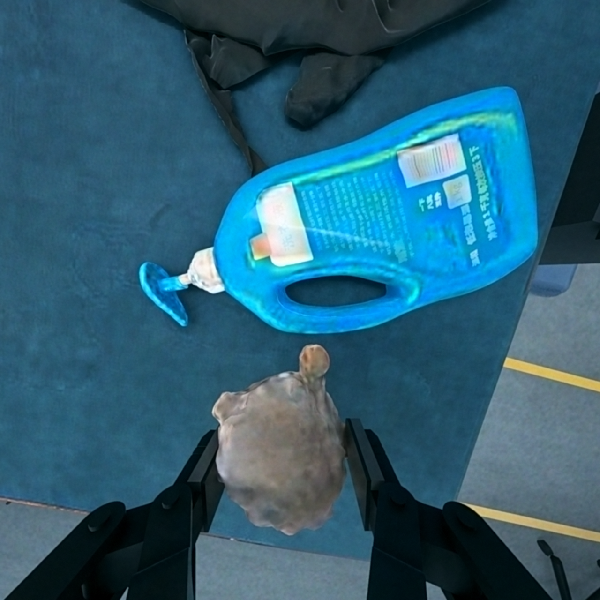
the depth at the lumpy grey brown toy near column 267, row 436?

Roughly 83mm.

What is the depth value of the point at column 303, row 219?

The camera is 141mm from the point at column 303, row 219.

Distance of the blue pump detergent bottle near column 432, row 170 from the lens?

I'd say 137mm.

